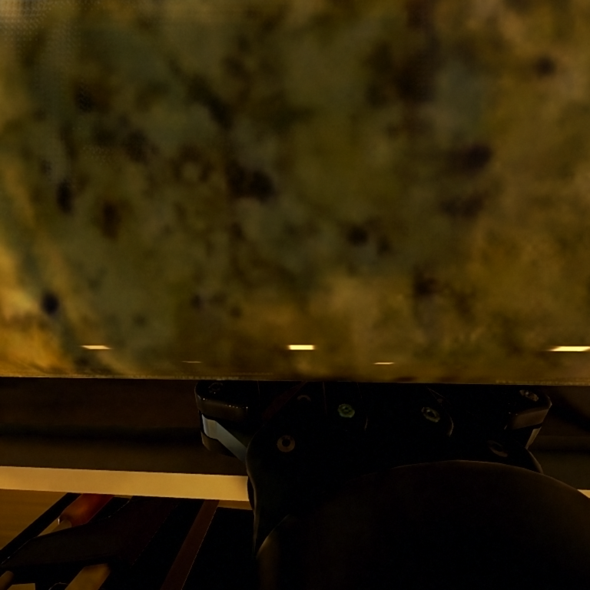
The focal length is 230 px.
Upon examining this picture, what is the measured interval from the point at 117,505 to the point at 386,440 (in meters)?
0.793

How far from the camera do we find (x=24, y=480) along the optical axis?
0.400 ft

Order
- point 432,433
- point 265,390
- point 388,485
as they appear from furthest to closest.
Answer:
point 265,390, point 432,433, point 388,485

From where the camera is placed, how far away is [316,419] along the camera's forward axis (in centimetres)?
7.5

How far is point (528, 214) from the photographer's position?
0.147 ft

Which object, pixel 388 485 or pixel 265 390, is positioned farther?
pixel 265 390

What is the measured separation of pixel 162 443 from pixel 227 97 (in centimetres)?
16.7

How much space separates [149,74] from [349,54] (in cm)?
4.1

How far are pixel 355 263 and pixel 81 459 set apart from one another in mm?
176

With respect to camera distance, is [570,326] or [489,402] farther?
[489,402]

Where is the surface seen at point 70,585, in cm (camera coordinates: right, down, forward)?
(-12.8, 16.6, 13.4)

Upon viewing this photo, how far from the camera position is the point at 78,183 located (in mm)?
52

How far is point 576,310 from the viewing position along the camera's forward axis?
0.045 m

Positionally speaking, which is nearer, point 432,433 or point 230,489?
point 432,433

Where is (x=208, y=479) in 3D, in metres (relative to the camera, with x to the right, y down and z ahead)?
(-0.042, 0.089, 0.113)

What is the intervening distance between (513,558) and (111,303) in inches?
3.04

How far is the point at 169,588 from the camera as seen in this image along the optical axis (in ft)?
0.625

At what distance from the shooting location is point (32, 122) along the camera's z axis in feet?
0.171

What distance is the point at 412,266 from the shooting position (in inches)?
1.86

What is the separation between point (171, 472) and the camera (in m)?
0.115

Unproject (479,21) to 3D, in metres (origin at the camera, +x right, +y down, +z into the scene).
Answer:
(0.034, -0.051, 0.044)

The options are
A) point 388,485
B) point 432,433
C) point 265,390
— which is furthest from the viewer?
point 265,390

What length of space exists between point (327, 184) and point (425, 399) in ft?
0.236
